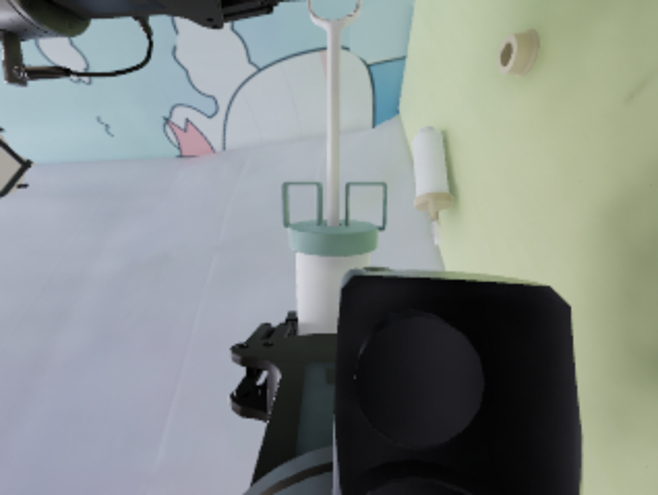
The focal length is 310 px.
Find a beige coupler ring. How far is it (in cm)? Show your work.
Location: (522, 46)
Edges: (499, 49), (537, 54)
Span in pixels = sqrt((537 - 499)**2 + (54 - 49)**2) = 38 px
True span ~ 3.2 cm
Distance = focal length * true span / span in pixels = 310 * 3.2 / 38 = 26.1 cm
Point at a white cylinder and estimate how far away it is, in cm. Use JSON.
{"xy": [431, 143], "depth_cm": 43.6}
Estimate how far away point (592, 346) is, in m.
0.20
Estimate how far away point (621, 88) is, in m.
0.17
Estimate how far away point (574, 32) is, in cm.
20.7
